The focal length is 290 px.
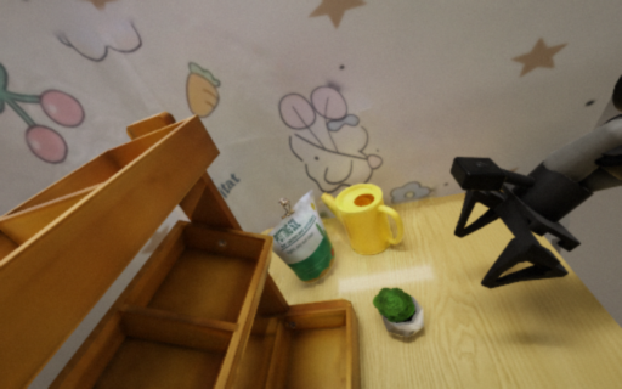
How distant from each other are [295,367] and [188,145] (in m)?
0.377

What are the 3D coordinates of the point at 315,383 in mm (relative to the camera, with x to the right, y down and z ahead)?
(6, 278, 430)

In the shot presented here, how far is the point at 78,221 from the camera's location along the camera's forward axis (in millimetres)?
171

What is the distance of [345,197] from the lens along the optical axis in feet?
1.996

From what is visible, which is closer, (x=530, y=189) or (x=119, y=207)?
(x=119, y=207)

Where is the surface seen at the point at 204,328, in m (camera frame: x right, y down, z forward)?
(-0.104, 0.132, 0.286)

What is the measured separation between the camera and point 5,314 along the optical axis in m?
0.132

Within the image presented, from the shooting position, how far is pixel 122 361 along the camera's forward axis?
11.33 inches

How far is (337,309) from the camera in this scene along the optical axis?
18.46 inches

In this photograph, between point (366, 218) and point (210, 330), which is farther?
point (366, 218)

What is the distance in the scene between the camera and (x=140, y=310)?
0.943 ft

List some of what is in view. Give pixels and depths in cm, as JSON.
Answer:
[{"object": "yellow watering can", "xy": [357, 208], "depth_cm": 56.4}, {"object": "green succulent", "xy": [393, 314], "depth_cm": 43.2}]

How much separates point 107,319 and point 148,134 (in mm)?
191

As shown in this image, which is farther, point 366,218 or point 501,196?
point 366,218

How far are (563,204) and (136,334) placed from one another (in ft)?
1.544

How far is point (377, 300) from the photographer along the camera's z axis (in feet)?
1.536

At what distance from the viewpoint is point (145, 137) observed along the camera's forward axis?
323 millimetres
